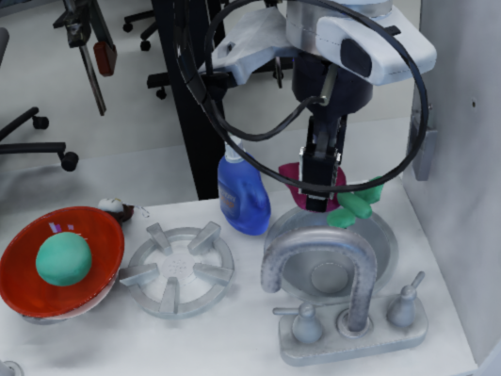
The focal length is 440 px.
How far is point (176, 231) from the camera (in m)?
0.56
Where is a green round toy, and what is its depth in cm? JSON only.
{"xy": [70, 254], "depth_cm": 45.8}
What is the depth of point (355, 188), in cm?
32.2
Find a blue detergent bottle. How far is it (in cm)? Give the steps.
Pixel: (250, 204)
Opposite edges: (219, 197), (267, 192)
Size in pixels = sqrt((267 - 219)^2 + (197 - 192)^2) = 48 px
True size: about 6.0 cm
Distance from the camera = focal length * true size / size in pixels = 440 * 6.0 / 48 = 55.0 cm
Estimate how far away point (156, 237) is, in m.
0.53
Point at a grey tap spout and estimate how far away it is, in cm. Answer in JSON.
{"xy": [323, 233], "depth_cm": 32.3}
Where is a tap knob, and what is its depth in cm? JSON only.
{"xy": [310, 332], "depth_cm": 39.3}
